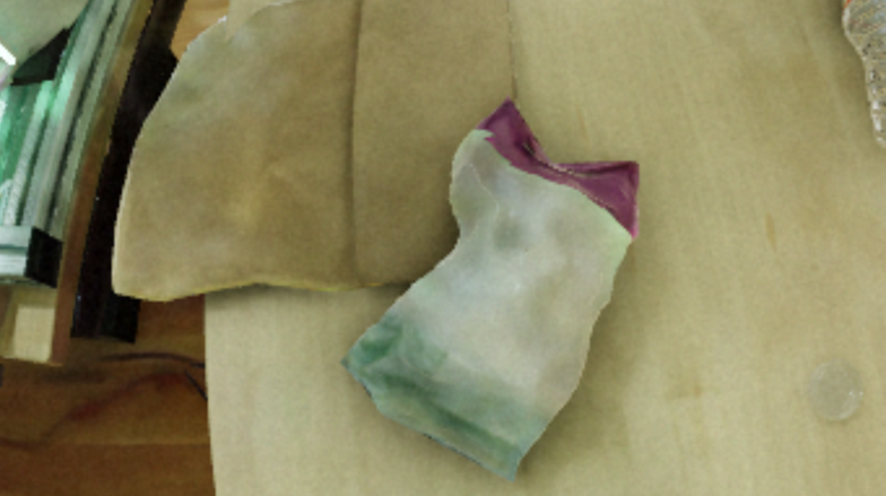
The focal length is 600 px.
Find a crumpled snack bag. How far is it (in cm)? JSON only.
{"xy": [565, 248], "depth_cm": 20.9}
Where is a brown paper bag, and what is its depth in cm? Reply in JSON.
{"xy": [352, 162], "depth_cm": 27.8}
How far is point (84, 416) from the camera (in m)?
0.977
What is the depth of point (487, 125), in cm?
24.3
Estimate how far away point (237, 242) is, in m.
0.252
